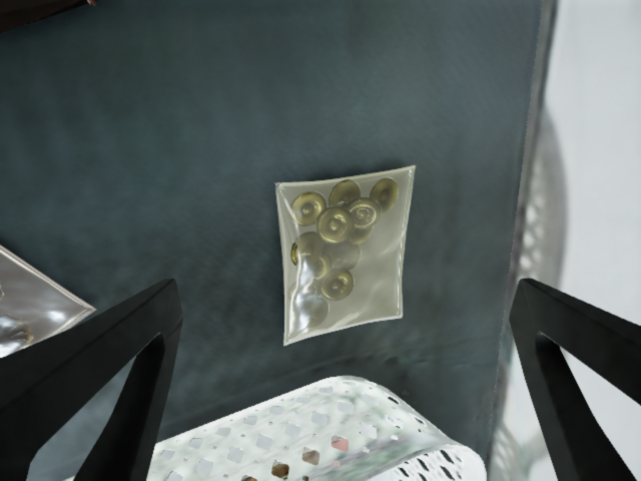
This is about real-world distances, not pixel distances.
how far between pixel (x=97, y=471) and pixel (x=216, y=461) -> 9.7 centimeters.
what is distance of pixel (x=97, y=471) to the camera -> 9.3 centimeters.
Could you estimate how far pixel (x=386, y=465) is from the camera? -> 16.4 centimeters.
